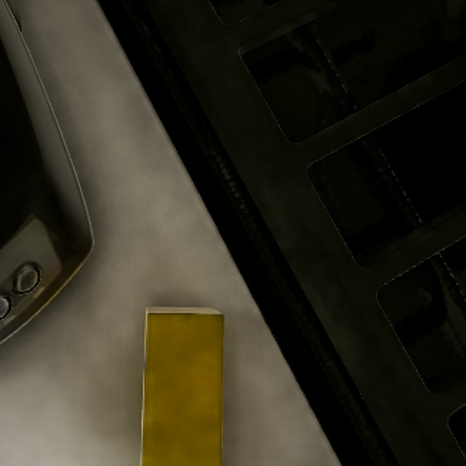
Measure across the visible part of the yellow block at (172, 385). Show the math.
Physical size ≈ 2.8 cm
Endpoints: (143, 385), (222, 387)
Size in the image = √((222 - 143)² + (387 - 385)²) = 79 px
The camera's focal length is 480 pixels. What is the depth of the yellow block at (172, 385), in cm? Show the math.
Distance from the camera = focal length × physical size / size in the image = 480 × 2.8 / 79 = 17.0 cm
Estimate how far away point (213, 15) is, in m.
0.17
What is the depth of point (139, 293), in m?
0.20
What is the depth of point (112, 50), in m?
0.21
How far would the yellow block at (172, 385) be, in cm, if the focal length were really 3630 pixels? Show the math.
Distance from the camera = focal length × physical size / size in the image = 3630 × 2.8 / 79 = 128.7 cm
